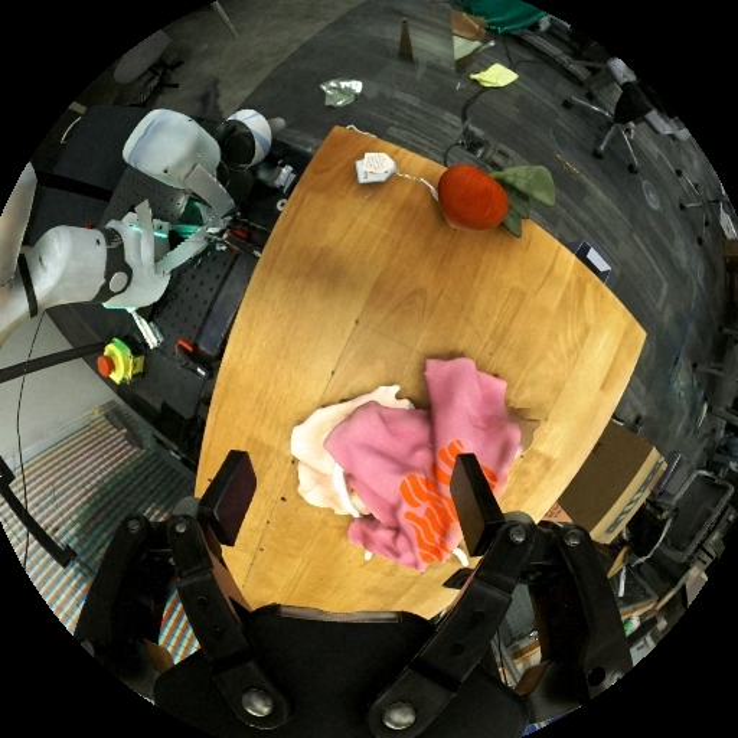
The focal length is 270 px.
Camera-to-white rounded equipment @ <179, 144> range? 0.182 metres.
How far is the leafy red produce @ <477, 205> from where the picture was taken? 0.215 metres.
Say whether the pale cloth @ <304, 440> sits closer to the lens than the emergency stop button @ <131, 358> does. (Y/N) Y.
Work out how far point <528, 277> is from the camera's viewpoint. 0.296 metres.
Is point <392, 525> further away from the camera than point <492, 496>? (Y/N) Y.
Please report the distance between the lens and point <257, 215>. 0.399 metres.
Point <591, 209> and point <165, 299>: which is further from the camera? Point <591, 209>.
Depth to point <224, 454>, please. 0.363 metres.
